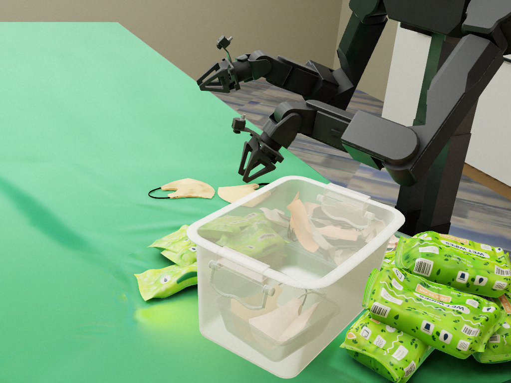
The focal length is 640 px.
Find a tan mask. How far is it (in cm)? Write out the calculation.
Location: (189, 187)
Endpoints: (155, 188), (213, 188)
Span in the image = 213 − 155 = 58 px
Real span ≈ 13.4 cm
Distance from the camera = focal length × real span ÷ span in the image = 640 × 13.4 ÷ 58 = 147.9 cm
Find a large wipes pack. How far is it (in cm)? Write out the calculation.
Location: (457, 315)
Endpoints: (366, 284), (490, 336)
Span in the image = √((490 − 366)² + (336 − 284)²) = 134 px
Real span ≈ 19.7 cm
Distance from the camera = focal length × real span ÷ span in the image = 640 × 19.7 ÷ 134 = 94.1 cm
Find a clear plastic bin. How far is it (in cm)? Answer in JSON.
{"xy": [262, 314], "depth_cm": 90.0}
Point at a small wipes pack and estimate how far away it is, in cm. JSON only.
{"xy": [190, 258], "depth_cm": 114.6}
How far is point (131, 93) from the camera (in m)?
2.142
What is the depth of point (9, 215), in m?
1.303
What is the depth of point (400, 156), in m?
1.280
